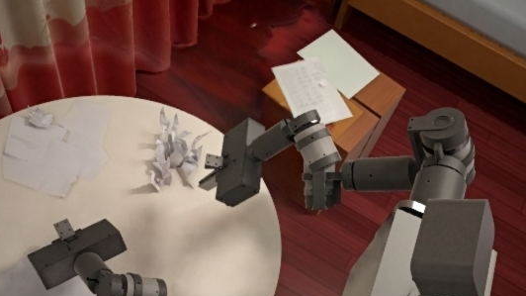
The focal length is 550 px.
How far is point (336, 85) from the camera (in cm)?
200.7
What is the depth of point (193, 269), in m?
1.229
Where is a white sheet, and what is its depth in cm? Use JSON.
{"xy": [348, 76], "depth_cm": 204.3}
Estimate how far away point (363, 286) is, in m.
0.860
